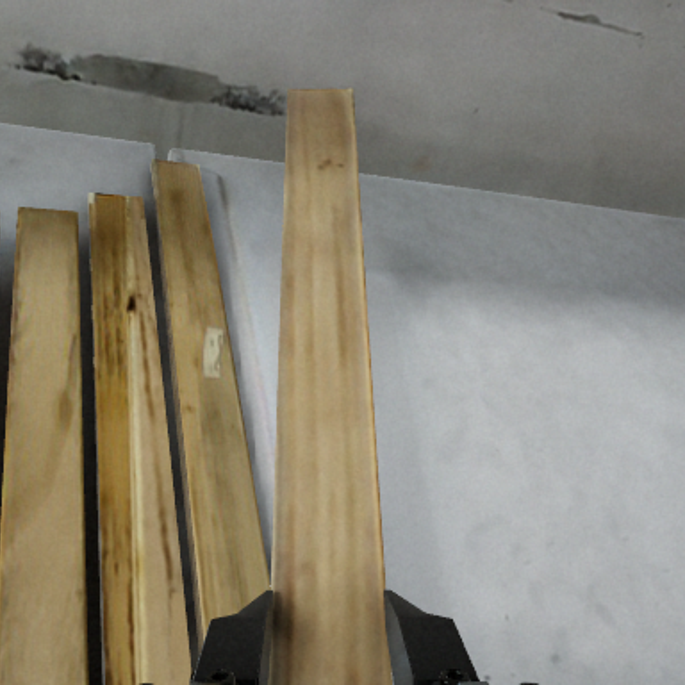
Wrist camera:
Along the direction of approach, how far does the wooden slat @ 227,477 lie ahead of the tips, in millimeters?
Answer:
Around 132 mm to go.
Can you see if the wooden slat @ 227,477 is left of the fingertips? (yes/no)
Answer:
yes
